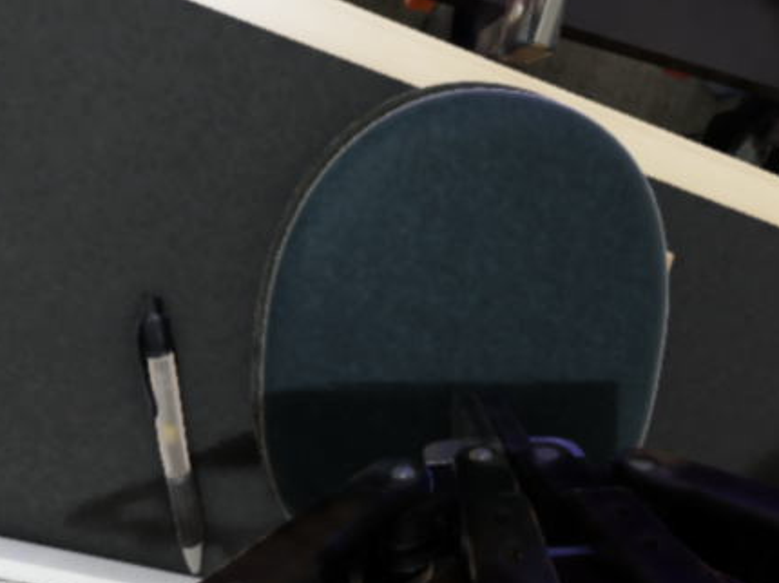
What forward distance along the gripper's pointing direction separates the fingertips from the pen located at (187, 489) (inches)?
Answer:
About 2.5 in along the axis.
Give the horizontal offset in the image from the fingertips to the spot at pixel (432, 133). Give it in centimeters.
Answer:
About 1.4 cm to the left, I think.
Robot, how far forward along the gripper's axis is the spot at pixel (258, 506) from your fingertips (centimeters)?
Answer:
I'd say 8.0 cm.
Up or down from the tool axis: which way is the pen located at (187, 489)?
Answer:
Move the gripper down.
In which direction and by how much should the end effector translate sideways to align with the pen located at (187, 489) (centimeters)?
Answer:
Looks like 11.7 cm to the left.
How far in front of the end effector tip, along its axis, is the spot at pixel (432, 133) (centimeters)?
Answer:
3.4 cm along the approach axis.
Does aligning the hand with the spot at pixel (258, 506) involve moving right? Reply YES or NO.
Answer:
NO
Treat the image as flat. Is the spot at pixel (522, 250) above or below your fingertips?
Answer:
In the image, the spot at pixel (522, 250) is above the fingertips.
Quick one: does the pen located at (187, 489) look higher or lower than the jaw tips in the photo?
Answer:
In the photo, the pen located at (187, 489) appears lower than the jaw tips.
